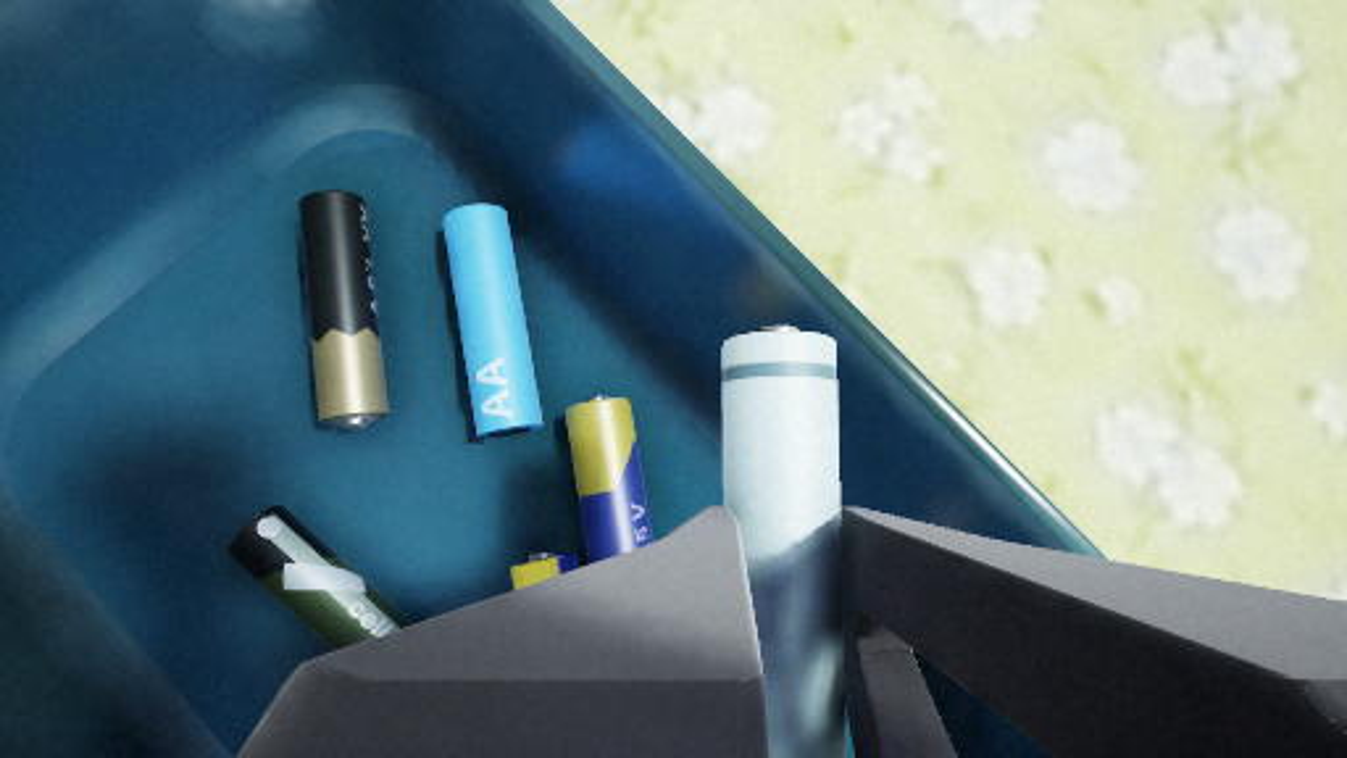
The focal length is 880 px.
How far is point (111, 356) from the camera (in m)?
0.19
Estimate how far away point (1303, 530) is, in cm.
19.7
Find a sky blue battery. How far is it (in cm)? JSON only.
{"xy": [488, 325], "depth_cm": 18.4}
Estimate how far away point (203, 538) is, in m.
0.19
